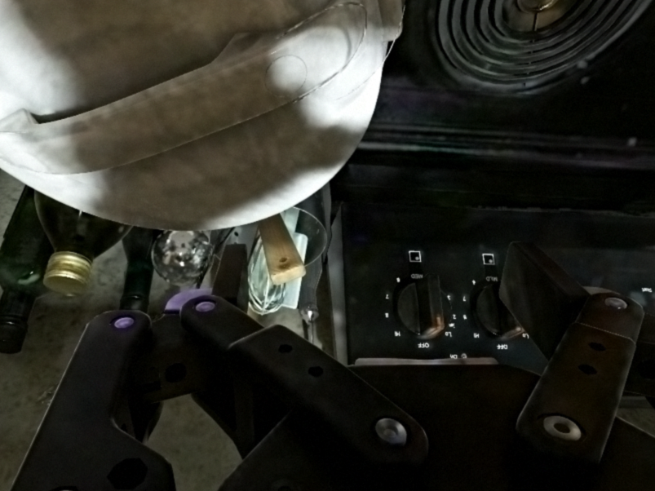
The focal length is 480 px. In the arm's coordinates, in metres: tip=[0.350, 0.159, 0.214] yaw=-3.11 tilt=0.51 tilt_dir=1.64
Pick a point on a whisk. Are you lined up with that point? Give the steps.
Whisk: at (282, 289)
Going straight down, the gripper lands at: (340, 61)
Error right in the image ≈ -0.032 m
Error up in the image ≈ -0.267 m
Image right, in the arm's axes = (cos(yaw), sin(yaw)) = (cos(-3.11), sin(-3.11)) = (-1.000, -0.032)
Image up, in the arm's axes = (-sin(yaw), cos(yaw)) = (0.032, -1.000)
Move = error right * image right + error up * image up = -0.032 * (-1.000, -0.032) + (-0.267) * (0.032, -1.000) = (0.023, 0.268) m
New position = tip + move = (0.350, 0.159) + (0.023, 0.268) = (0.373, 0.427) m
Length of the move = sqrt(0.023^2 + 0.268^2) = 0.269 m
Lined up (within 0.02 m)? 0.269 >= 0.02, so no
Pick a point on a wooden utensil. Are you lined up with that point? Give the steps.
Wooden utensil: at (284, 262)
Going straight down, the gripper lands at: (340, 61)
Error right in the image ≈ -0.030 m
Error up in the image ≈ -0.157 m
Image right, in the arm's axes = (cos(yaw), sin(yaw)) = (cos(-3.11), sin(-3.11)) = (-1.000, -0.032)
Image up, in the arm's axes = (-sin(yaw), cos(yaw)) = (0.032, -1.000)
Move = error right * image right + error up * image up = -0.030 * (-1.000, -0.032) + (-0.157) * (0.032, -1.000) = (0.025, 0.158) m
New position = tip + move = (0.350, 0.159) + (0.025, 0.158) = (0.375, 0.317) m
Length of the move = sqrt(0.025^2 + 0.158^2) = 0.160 m
Lined up (within 0.02 m)? 0.160 >= 0.02, so no
